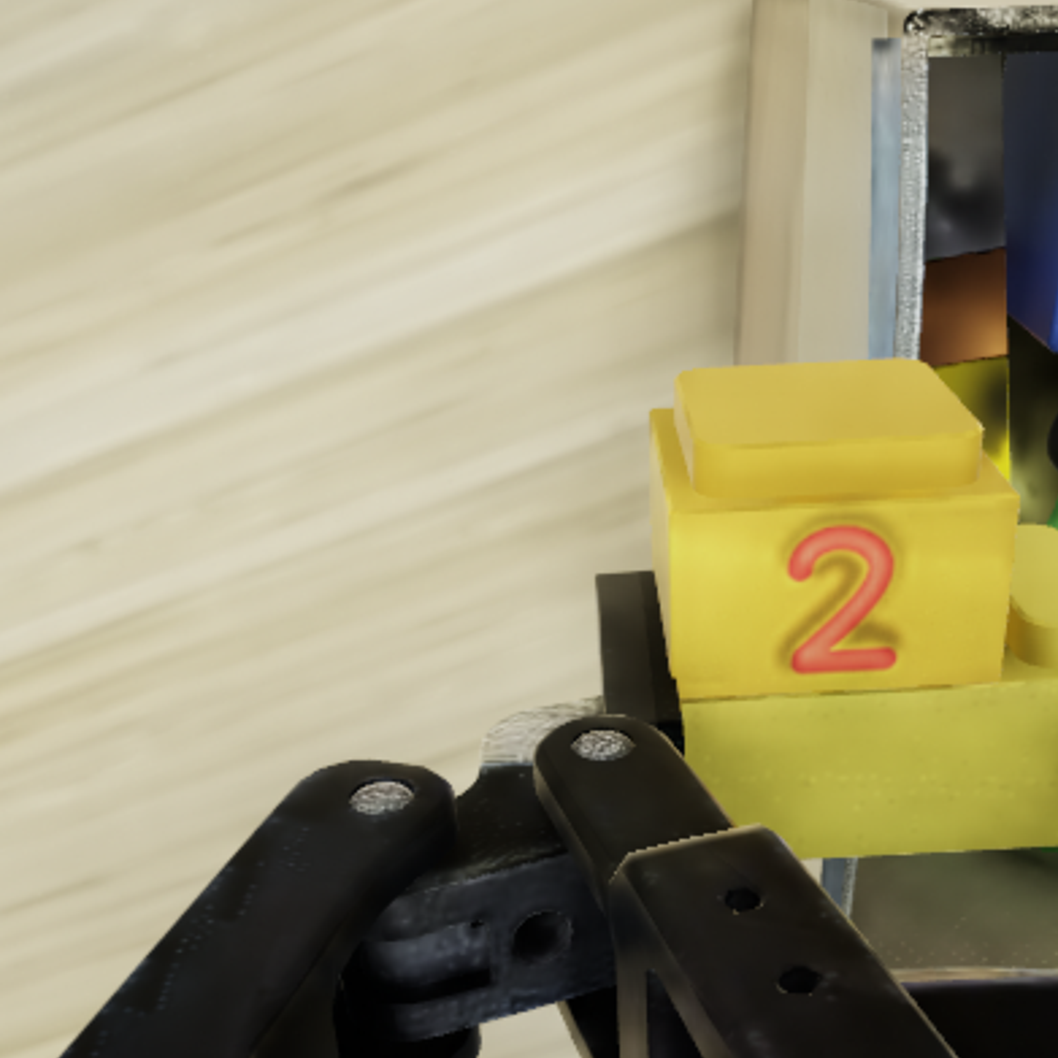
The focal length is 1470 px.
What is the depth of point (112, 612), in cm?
32.9
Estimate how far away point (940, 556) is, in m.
0.134
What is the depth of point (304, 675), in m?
0.339
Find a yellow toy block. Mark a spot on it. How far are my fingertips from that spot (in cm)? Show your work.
Where the fingertips would meet: at (862, 631), depth ≈ 17.0 cm
Yellow toy block: at (807, 520), depth ≈ 13.2 cm
Ahead = object depth - fingertip depth = 13.2 - 17.0 = -3.8 cm
Right of the fingertips ≈ -1.2 cm
Down from the fingertips ≈ -0.7 cm
Straight-line distance = sqrt(ahead^2 + right^2 + down^2) = sqrt((-3.8)^2 + (-1.2)^2 + (-0.7)^2) = 4.0 cm
